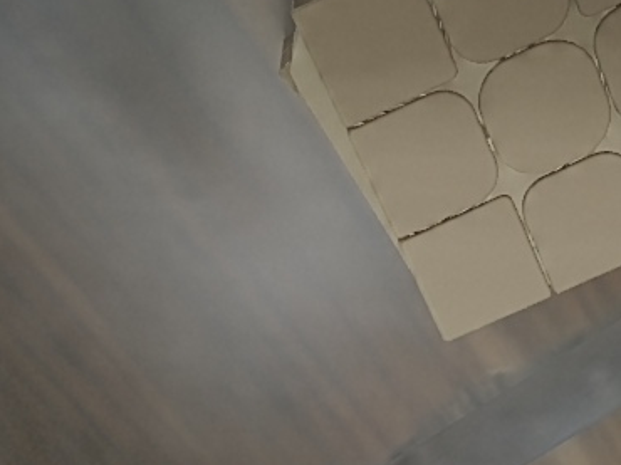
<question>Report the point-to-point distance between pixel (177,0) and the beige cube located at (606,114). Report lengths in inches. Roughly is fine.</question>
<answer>3 in</answer>
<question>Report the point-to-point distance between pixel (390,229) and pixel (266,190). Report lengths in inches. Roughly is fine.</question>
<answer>2 in</answer>
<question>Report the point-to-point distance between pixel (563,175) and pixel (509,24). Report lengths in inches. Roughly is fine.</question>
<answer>1 in</answer>
